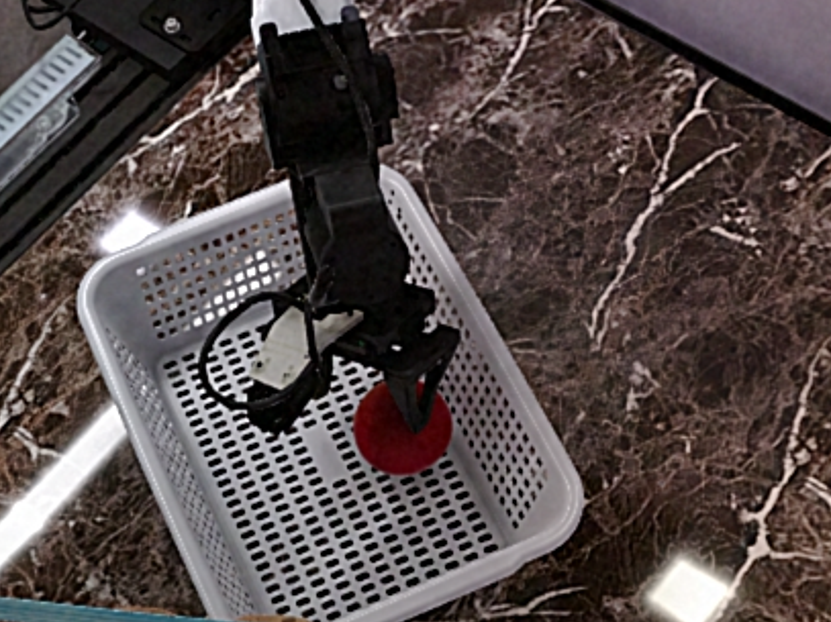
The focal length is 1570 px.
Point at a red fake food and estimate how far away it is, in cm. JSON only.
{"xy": [386, 423], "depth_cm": 113.0}
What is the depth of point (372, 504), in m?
1.183
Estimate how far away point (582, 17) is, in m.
1.378
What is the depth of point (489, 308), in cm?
125.2
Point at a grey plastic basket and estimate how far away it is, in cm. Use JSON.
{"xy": [113, 276], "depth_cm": 117.1}
